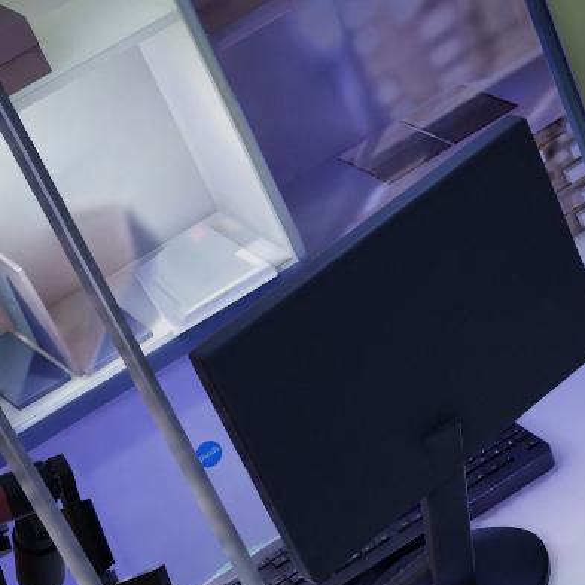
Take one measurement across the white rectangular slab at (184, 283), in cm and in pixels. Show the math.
True span ≈ 19.1 cm
Edge pixels: (154, 303), (241, 247)
Apparent span = √((241 − 154)² + (303 − 247)²) = 103 px
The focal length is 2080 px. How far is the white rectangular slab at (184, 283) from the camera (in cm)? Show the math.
Distance = focal length × true span ÷ apparent span = 2080 × 19.1 ÷ 103 = 385.7 cm
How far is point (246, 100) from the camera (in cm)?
396.7
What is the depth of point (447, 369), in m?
2.17
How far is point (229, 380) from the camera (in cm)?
200.6
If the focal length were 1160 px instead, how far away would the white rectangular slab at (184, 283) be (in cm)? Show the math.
Distance = focal length × true span ÷ apparent span = 1160 × 19.1 ÷ 103 = 215.1 cm
